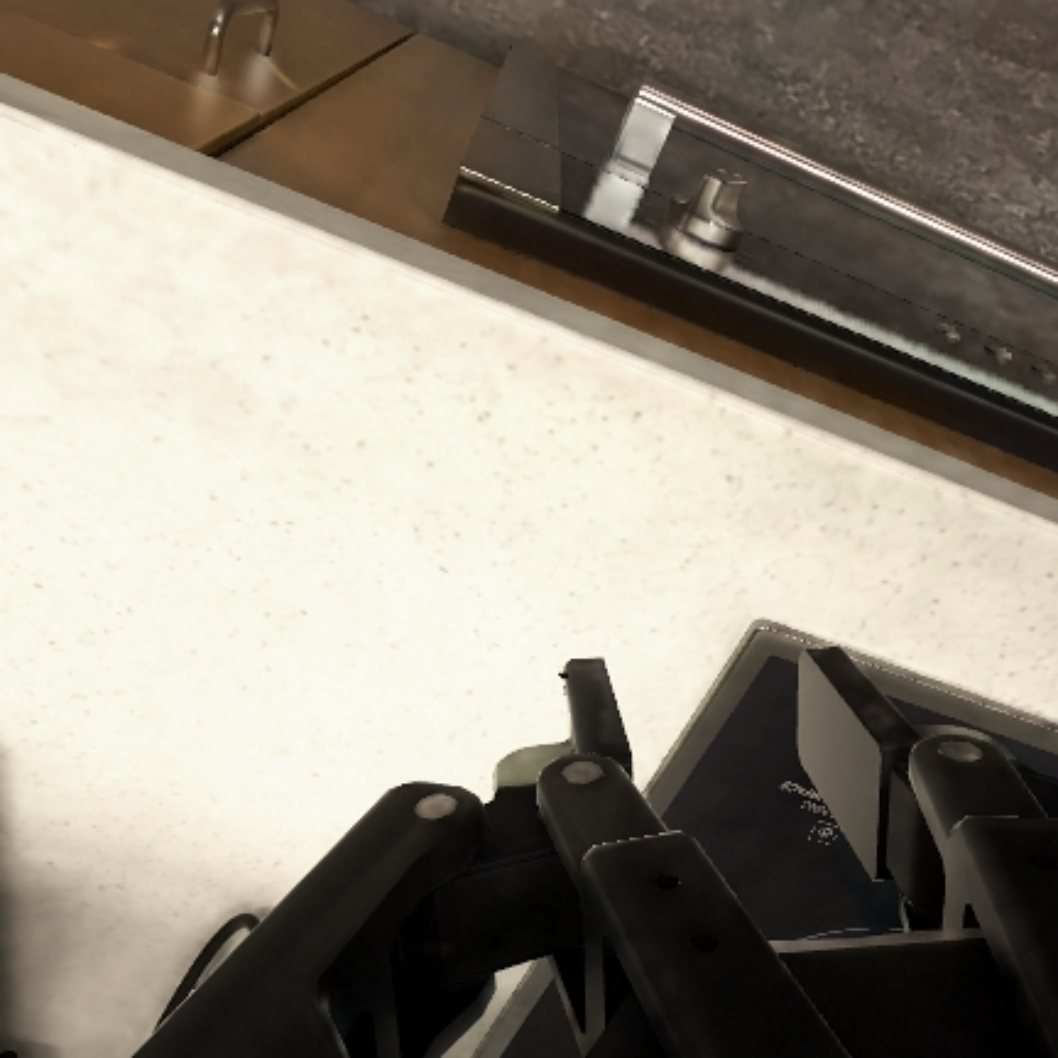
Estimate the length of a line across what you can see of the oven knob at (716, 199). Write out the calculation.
Physical size ~ 3.5 cm
Endpoints: (697, 239), (729, 174)
Apparent size = sqrt((729 - 697)**2 + (239 - 174)**2) = 72 px
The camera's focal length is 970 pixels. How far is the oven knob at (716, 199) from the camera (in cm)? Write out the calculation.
Depth = focal length * physical size / apparent size = 970 * 3.5 / 72 = 47.2 cm
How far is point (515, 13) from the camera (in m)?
1.016
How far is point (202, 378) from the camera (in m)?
0.291
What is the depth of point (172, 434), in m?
0.300
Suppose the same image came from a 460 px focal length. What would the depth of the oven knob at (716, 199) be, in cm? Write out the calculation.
Depth = focal length * physical size / apparent size = 460 * 3.5 / 72 = 22.4 cm
